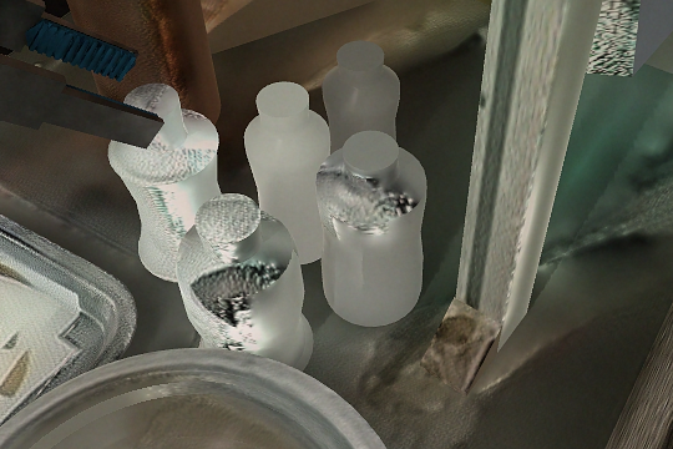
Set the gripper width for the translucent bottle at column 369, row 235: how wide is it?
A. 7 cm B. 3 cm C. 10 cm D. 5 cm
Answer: D
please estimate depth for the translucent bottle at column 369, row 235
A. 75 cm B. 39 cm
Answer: B
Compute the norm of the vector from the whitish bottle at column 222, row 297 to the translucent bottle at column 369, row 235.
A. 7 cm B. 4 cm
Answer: A
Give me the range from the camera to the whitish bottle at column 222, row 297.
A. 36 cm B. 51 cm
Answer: A
